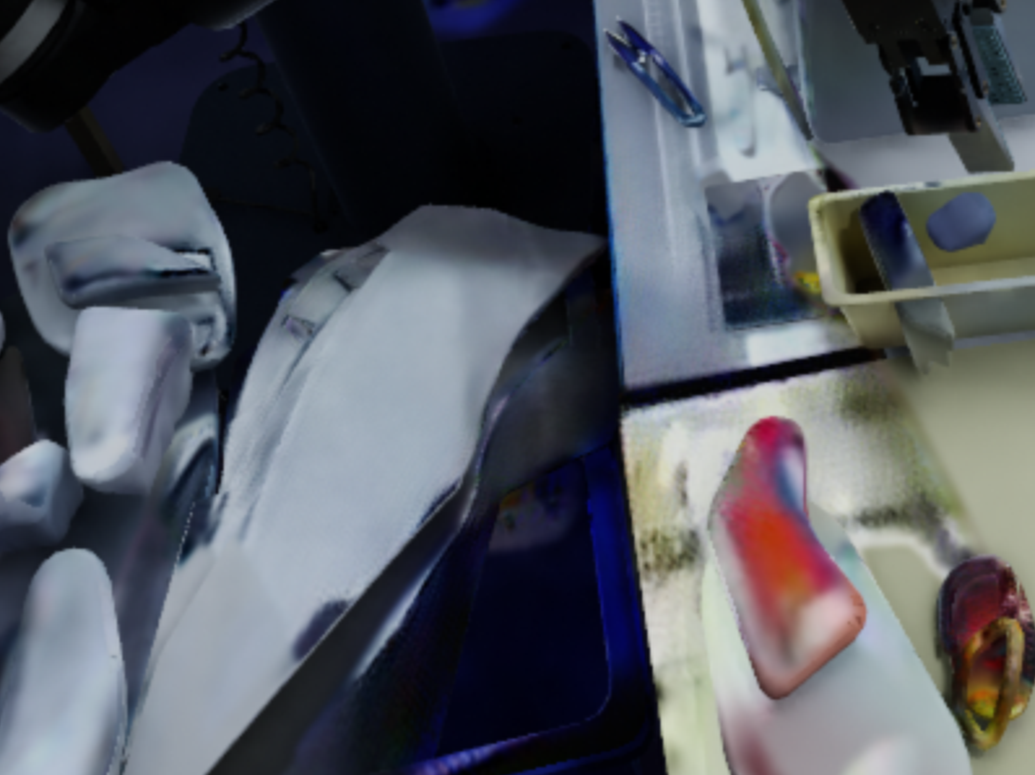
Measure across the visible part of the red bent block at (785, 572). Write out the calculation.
True size ~ 12.7 cm
Endpoints: (740, 444), (819, 668)
Size in the image = sqrt((819 - 740)**2 + (668 - 444)**2) = 238 px
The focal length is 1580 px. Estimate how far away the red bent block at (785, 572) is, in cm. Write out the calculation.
Distance from the camera = focal length * true size / size in the image = 1580 * 12.7 / 238 = 84.3 cm
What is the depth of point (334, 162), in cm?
160.4
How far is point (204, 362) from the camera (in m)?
1.154
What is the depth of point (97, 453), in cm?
106.5
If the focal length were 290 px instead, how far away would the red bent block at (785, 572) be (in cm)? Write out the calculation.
Distance from the camera = focal length * true size / size in the image = 290 * 12.7 / 238 = 15.5 cm
